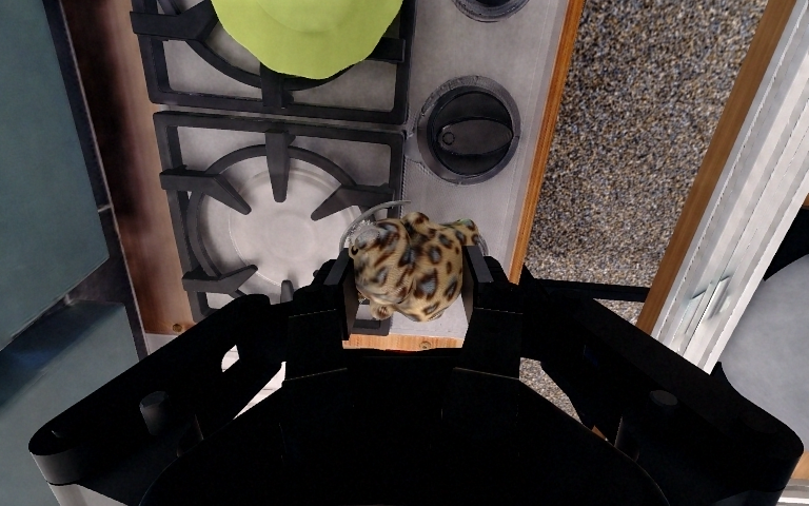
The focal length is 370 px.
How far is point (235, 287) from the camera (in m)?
0.231
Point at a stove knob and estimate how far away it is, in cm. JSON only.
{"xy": [484, 134], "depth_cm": 19.1}
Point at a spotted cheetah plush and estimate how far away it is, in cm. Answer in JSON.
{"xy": [430, 271], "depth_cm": 14.4}
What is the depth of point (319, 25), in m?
0.168
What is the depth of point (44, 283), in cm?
16.2
